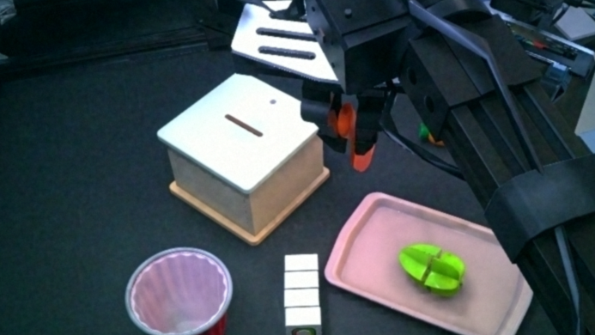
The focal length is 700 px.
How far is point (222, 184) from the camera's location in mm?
818

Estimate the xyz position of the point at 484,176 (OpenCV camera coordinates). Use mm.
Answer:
(69, 3, 259)

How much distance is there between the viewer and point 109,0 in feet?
4.029

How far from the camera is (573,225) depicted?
244 millimetres

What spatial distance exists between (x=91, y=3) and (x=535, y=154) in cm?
110.6

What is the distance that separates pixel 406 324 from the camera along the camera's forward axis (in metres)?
0.769

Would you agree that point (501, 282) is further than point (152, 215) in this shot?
No

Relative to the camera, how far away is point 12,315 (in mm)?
798

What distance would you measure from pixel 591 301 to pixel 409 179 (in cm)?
68.5

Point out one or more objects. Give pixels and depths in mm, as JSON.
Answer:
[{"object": "white block", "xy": [306, 300], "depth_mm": 751}, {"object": "round container", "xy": [185, 279], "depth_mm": 739}]

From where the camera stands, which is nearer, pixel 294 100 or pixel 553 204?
pixel 553 204

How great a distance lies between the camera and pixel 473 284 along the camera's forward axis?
31.35 inches

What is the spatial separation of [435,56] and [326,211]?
613 mm

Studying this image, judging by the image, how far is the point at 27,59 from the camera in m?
1.090

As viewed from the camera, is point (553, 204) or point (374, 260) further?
point (374, 260)

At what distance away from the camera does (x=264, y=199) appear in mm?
822

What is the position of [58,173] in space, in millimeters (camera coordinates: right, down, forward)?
(-321, 9, 946)

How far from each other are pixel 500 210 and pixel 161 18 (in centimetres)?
101.6
